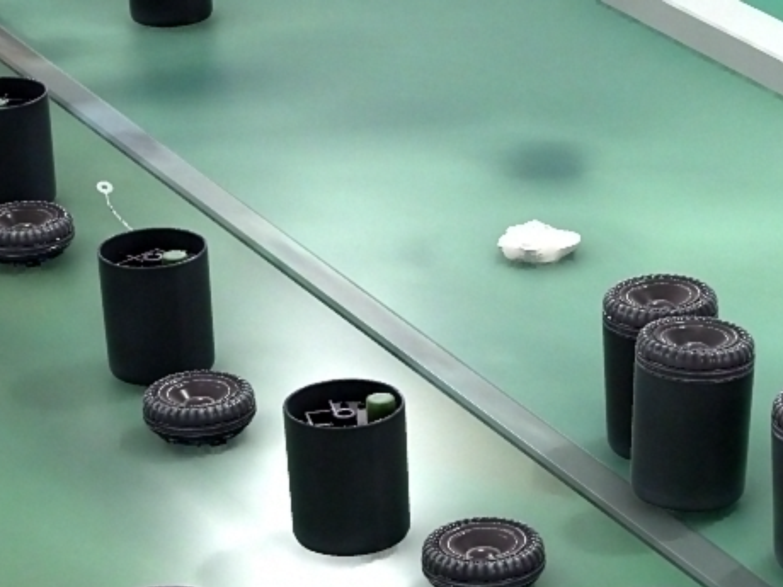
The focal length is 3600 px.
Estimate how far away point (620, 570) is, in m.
1.80
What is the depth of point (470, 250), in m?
2.20
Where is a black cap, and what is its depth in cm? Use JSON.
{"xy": [489, 574], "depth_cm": 175.9}
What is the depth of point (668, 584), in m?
1.79
